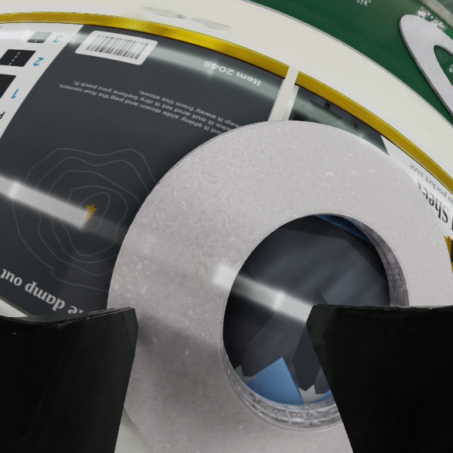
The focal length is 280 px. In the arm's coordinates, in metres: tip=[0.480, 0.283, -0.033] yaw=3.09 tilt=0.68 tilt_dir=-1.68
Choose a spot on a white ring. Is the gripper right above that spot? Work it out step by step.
White ring: at (182, 306)
Spot straight below the gripper: (222, 301)
Offset right in the image ≈ -0.017 m
Offset up in the image ≈ -0.003 m
Image right, in the arm's axes = (cos(yaw), sin(yaw)) = (cos(3.09), sin(3.09)) = (-0.999, 0.052)
Image up, in the arm's axes = (-sin(yaw), cos(yaw)) = (-0.052, -0.999)
Move = offset right * image right + offset up * image up = -0.017 * (-0.999, 0.052) + (-0.003) * (-0.052, -0.999) = (0.017, 0.002) m
Target = tip + move = (0.480, 0.283) + (0.017, 0.002) = (0.497, 0.285) m
Length of the move = sqrt(0.017^2 + 0.002^2) = 0.017 m
Lined up (within 0.02 m)? 0.017 < 0.02, so yes
